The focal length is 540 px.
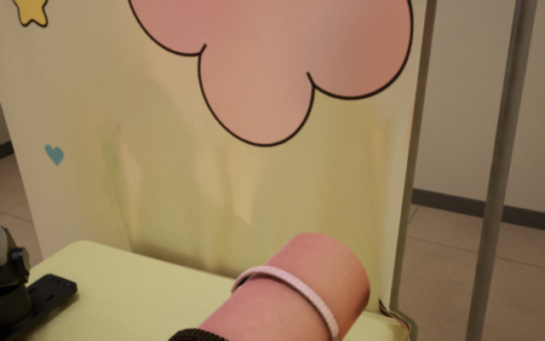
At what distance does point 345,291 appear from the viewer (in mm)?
569

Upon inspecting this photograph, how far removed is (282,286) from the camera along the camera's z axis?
539 millimetres

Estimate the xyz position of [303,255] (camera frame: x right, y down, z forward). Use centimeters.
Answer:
(3.4, 9.1, 58.2)

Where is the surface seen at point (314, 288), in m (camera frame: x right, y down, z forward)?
(0.043, 0.119, 0.546)

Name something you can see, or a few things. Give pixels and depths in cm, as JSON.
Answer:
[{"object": "light pink headband", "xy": [303, 289], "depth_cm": 52.9}]

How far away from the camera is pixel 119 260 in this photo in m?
0.941

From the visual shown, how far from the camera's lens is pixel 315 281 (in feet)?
1.814

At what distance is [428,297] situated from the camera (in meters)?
1.947

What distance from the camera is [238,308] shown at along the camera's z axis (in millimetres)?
514

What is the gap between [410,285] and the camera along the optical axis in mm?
2012

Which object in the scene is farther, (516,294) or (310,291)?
(516,294)

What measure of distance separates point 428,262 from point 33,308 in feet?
5.483

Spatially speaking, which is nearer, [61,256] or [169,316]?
[169,316]

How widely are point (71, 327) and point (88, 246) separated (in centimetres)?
21.8

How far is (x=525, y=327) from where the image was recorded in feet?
5.866

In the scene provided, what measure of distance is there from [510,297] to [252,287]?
1671 millimetres

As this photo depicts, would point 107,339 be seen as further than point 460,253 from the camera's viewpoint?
No

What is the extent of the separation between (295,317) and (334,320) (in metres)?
0.044
